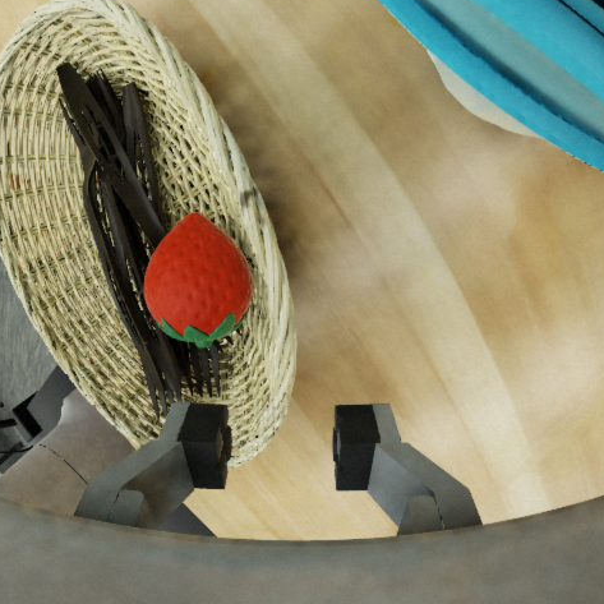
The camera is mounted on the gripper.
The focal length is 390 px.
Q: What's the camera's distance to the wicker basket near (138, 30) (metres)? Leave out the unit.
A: 0.095
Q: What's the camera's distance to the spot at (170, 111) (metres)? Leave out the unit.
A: 0.154
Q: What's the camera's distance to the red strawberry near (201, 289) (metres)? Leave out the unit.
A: 0.135
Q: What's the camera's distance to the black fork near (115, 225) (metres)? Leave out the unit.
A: 0.165
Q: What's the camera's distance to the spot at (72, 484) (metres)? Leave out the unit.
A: 0.276
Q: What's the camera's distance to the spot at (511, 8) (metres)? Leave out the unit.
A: 0.012
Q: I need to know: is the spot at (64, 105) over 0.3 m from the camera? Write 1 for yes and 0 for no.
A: 0
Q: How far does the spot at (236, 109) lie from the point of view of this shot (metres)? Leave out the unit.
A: 0.154
